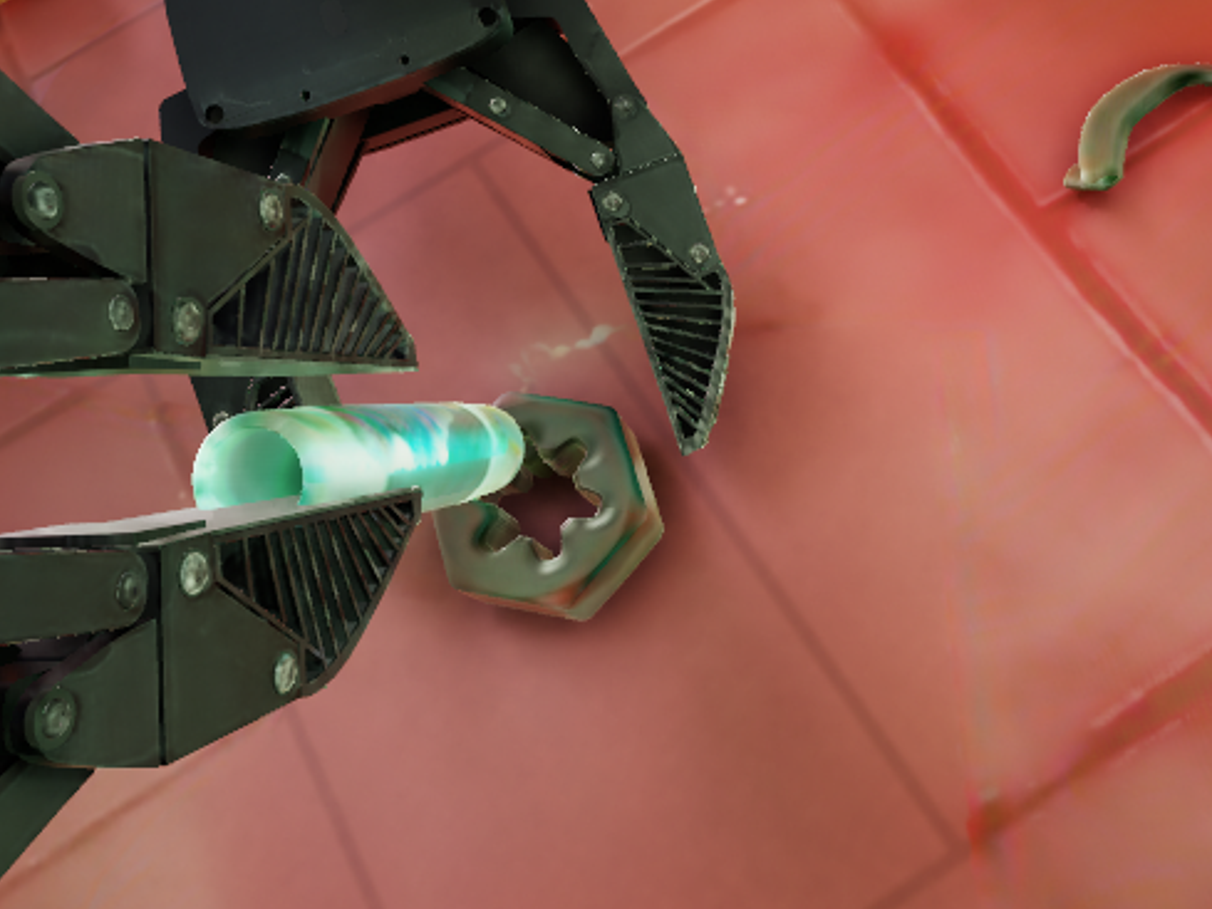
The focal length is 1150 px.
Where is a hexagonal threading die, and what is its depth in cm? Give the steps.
Pixel: (539, 583)
Edges: (500, 606), (612, 406)
Span in pixels = √((612 − 500)² + (606 − 406)²) = 229 px
Physical span ≈ 5.8 cm
Distance = focal length × physical span / span in pixels = 1150 × 5.8 / 229 = 29.1 cm
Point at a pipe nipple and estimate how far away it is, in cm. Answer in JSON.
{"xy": [452, 454], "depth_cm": 21.3}
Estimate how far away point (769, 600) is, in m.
0.297
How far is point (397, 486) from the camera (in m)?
0.191
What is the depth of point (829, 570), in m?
0.298
